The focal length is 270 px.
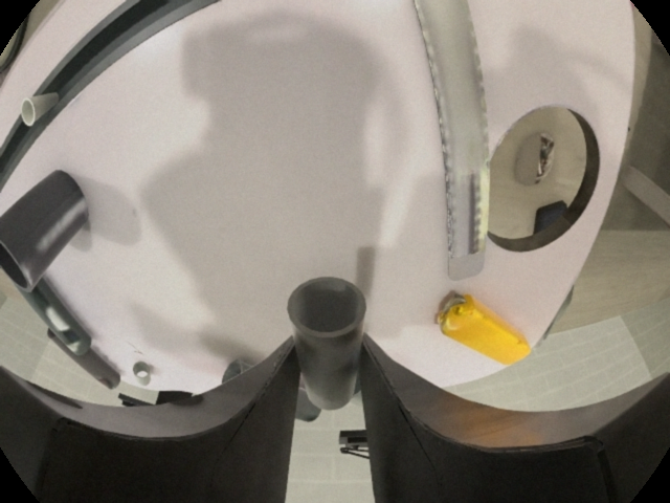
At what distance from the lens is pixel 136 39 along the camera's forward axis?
0.189 feet

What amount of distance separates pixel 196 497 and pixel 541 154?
0.494 metres

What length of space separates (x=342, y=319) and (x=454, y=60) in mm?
109

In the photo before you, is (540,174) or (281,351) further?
(540,174)

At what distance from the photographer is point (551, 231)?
0.421ft

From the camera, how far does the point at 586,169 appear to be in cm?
10.2

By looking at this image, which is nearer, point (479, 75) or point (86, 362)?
point (479, 75)

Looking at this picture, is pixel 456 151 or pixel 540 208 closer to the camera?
pixel 456 151

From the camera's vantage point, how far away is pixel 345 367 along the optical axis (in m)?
0.096

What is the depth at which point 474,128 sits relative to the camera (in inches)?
3.36

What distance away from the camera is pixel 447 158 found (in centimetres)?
9.4

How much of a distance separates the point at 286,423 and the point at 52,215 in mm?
146

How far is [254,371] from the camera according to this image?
6.9 cm

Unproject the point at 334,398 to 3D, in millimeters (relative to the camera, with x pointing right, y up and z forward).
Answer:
(0, -70, 114)

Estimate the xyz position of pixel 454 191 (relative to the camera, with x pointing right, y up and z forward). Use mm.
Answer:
(51, 26, 104)

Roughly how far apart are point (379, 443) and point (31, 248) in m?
0.165

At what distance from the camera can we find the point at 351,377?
0.107 metres
